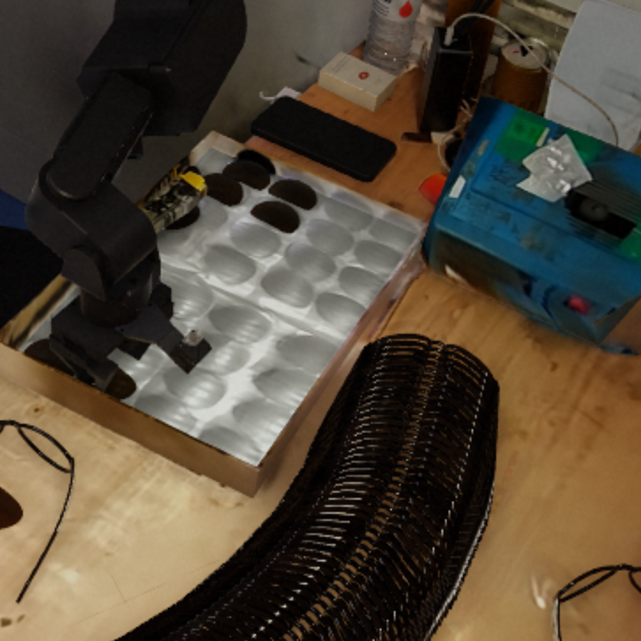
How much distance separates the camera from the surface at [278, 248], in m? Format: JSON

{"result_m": 1.42}

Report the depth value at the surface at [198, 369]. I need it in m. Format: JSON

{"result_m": 1.28}

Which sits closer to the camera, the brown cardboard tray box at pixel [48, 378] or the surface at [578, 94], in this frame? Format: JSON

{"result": "brown cardboard tray box at pixel [48, 378]"}

